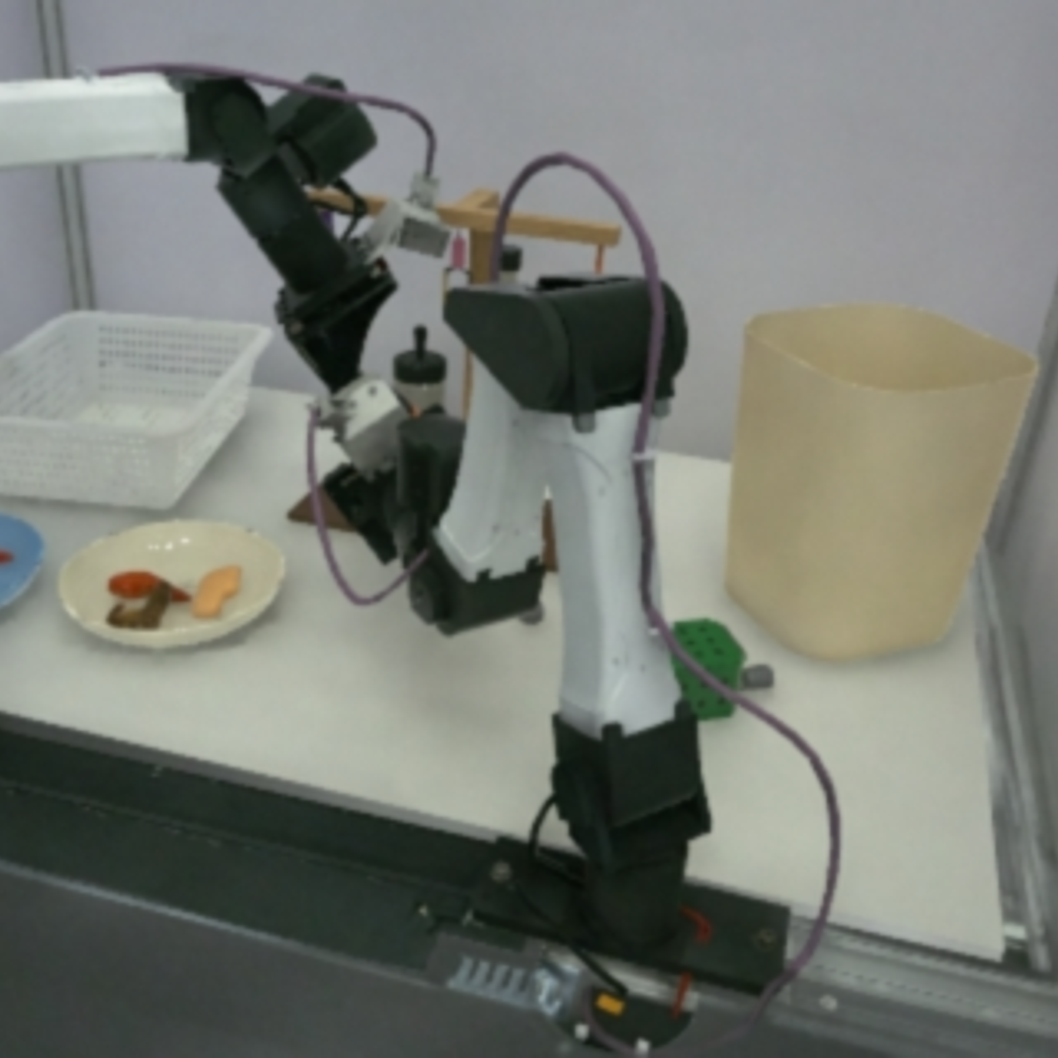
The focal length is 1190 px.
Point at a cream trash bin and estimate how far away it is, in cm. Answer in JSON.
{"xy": [907, 467], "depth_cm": 95.5}
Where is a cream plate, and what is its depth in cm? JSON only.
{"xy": [183, 560], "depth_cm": 116.0}
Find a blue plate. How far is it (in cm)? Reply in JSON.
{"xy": [14, 533], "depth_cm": 116.3}
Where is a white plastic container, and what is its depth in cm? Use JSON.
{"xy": [180, 451], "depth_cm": 122.9}
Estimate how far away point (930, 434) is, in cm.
94.4
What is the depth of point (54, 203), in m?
1.536
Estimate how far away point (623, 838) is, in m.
0.728
